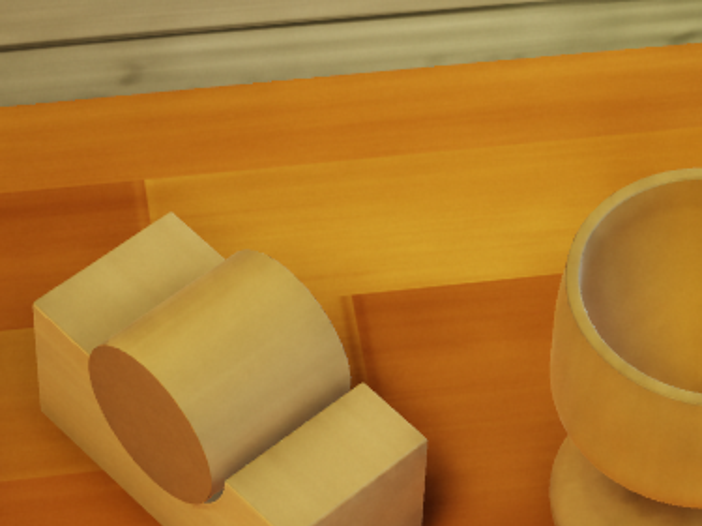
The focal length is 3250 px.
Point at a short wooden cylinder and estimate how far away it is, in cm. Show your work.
Pixel: (227, 358)
Edge pixels: (121, 443), (321, 308)
Size in the image = √((321 - 121)² + (443 - 308)²) = 241 px
Physical size ≈ 3.9 cm
Depth = focal length · physical size / size in the image = 3250 · 3.9 / 241 = 52.6 cm
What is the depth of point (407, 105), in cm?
57.7
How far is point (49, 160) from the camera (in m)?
0.56
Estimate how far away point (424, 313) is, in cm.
54.9
